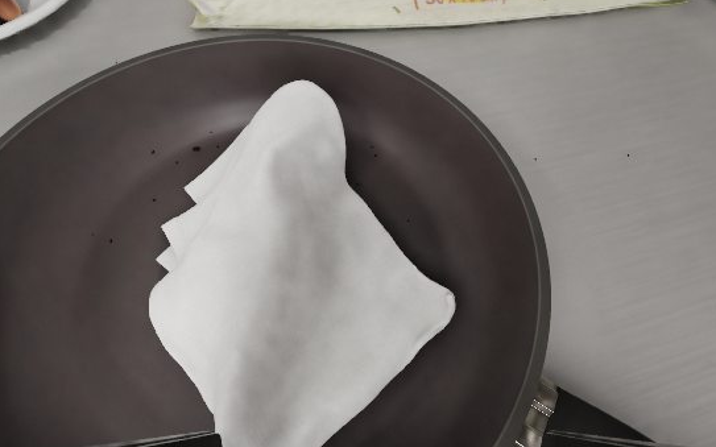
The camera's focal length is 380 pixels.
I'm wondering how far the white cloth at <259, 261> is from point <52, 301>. 14.4 cm
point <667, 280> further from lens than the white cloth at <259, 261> yes
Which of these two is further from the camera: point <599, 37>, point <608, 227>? The more distant is point <599, 37>.
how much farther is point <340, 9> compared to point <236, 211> Approximately 16.4 cm.
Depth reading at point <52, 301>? Somewhere near 22.9 cm.
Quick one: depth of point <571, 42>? The camera is 36.8 cm from point <571, 42>.
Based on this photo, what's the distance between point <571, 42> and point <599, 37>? About 3.3 cm apart.
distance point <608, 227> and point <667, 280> Just about 5.1 cm.
